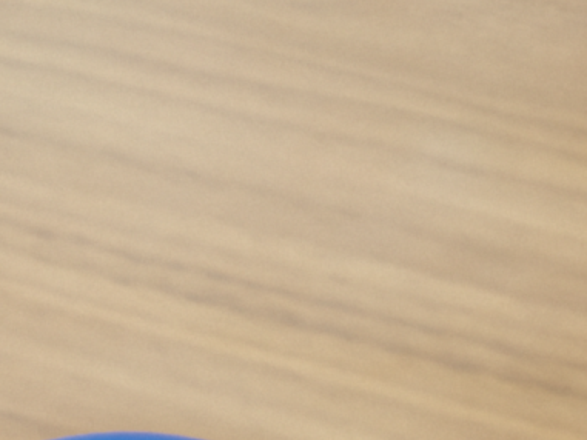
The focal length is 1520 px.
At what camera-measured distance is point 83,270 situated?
227 millimetres

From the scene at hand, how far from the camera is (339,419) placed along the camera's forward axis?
0.21 m

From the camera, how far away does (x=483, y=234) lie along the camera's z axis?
0.782ft

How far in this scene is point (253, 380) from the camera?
0.22 metres

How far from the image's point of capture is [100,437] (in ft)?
0.56

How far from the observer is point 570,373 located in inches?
8.80

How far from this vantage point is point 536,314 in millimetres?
230

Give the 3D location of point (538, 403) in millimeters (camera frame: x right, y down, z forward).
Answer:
(35, 26, 220)

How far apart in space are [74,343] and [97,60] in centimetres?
5.8

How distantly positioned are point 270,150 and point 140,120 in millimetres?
22

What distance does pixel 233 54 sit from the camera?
25.8 centimetres

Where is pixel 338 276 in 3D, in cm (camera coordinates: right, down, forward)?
(0.7, 0.9, 23.1)

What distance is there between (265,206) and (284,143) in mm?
14

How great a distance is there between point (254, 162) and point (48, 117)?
0.114 ft

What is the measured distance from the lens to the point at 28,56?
0.25 m

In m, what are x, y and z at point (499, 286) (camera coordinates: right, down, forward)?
(0.031, 0.010, 0.232)

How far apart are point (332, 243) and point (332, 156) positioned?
0.059ft
